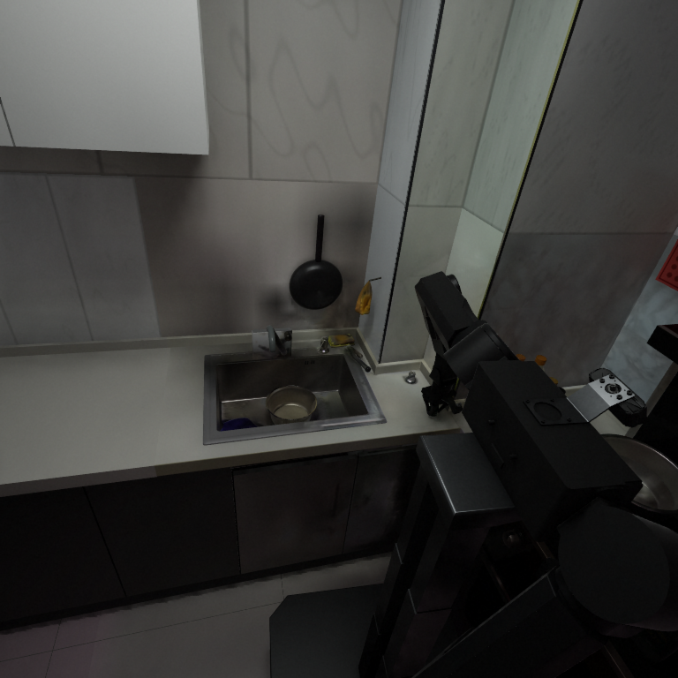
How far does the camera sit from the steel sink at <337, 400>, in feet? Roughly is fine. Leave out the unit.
6

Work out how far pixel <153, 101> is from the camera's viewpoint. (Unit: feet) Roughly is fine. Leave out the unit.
3

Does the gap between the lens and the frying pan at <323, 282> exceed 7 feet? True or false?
False

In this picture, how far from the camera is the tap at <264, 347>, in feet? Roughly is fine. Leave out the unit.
5

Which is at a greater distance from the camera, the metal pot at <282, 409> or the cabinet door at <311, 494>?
metal pot

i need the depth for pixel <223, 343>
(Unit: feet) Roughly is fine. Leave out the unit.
6

